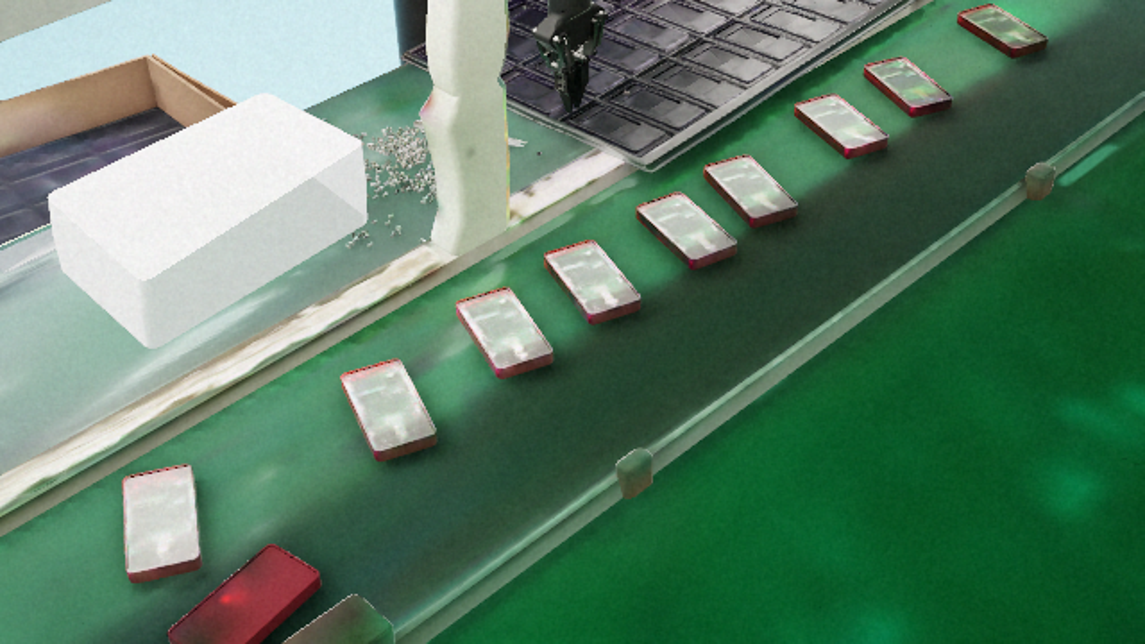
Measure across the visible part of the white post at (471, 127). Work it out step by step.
Real span ~ 8.6 cm
Edges: (424, 127), (507, 127)
Span in pixels = 507 - 424 = 83 px
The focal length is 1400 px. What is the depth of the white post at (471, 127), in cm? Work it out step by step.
Depth = focal length * real span / span in pixels = 1400 * 8.6 / 83 = 145.1 cm
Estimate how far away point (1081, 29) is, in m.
1.875
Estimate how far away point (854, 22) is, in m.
1.849
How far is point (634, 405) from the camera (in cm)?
132.1
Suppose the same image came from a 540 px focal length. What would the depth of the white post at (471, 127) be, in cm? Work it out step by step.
Depth = focal length * real span / span in pixels = 540 * 8.6 / 83 = 56.0 cm
